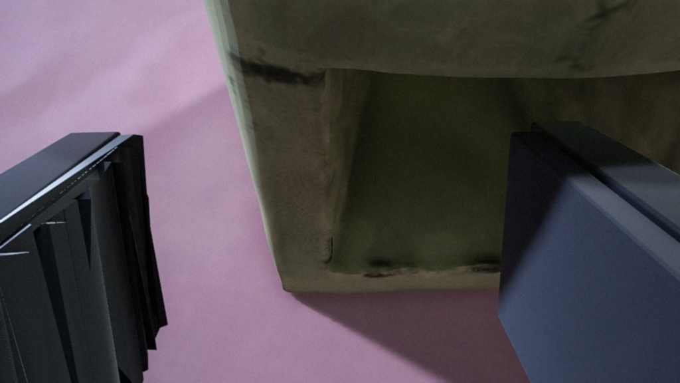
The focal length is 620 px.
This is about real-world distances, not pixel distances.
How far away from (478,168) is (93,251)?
3.71 inches

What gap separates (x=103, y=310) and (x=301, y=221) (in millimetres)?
43

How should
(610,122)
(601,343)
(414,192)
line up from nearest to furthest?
1. (601,343)
2. (610,122)
3. (414,192)

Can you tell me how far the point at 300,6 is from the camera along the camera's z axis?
62 mm

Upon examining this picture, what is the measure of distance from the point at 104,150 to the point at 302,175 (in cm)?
2.9

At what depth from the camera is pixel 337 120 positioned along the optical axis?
9.9cm

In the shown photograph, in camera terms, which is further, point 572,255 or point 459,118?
point 459,118

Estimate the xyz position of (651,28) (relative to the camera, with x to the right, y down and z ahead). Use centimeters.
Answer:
(3.1, -1.6, 6.1)

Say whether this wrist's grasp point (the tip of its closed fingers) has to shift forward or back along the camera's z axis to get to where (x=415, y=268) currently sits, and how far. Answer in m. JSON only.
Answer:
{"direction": "forward", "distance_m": 0.039}

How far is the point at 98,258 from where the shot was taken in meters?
0.064

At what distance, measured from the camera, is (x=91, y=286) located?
6.2cm

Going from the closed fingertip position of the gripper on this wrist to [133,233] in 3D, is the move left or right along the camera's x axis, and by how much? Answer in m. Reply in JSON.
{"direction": "left", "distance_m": 0.024}

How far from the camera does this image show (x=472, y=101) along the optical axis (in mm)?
148

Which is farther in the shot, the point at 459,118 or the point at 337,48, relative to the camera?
the point at 459,118

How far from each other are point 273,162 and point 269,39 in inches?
0.98

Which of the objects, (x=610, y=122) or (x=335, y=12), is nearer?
(x=335, y=12)

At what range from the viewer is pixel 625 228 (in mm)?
50

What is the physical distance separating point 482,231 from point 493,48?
0.071 m

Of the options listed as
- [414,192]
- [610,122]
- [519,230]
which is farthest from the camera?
[414,192]

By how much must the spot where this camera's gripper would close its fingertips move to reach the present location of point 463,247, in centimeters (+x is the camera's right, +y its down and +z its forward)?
(2.7, 0.6, 4.4)

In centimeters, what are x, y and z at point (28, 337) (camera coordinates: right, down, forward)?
(-2.5, 1.1, 4.9)

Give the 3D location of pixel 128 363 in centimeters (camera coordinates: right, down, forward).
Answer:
(-2.4, 2.0, 7.2)

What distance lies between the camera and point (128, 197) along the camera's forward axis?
0.074m

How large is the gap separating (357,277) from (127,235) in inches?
2.45

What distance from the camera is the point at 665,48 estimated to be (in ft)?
0.211

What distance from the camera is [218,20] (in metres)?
0.069

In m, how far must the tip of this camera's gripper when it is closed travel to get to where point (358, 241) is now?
0.045
